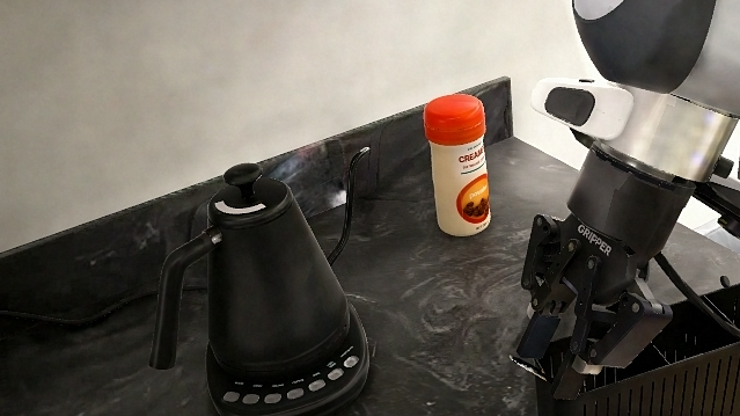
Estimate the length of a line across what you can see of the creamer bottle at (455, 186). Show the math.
Actual span ≈ 6.7 cm
Edge pixels: (434, 189), (487, 184)
Span in the image = √((487 - 434)² + (189 - 184)²) = 53 px
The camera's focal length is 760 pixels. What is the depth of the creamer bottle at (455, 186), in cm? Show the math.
Distance from the camera = focal length × actual span / span in the image = 760 × 6.7 / 53 = 96.1 cm
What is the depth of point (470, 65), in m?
1.128
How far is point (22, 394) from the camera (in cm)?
78.9
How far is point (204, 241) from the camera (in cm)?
67.9
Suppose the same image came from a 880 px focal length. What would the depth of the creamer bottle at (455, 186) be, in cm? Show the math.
Distance from the camera = focal length × actual span / span in the image = 880 × 6.7 / 53 = 111.2 cm
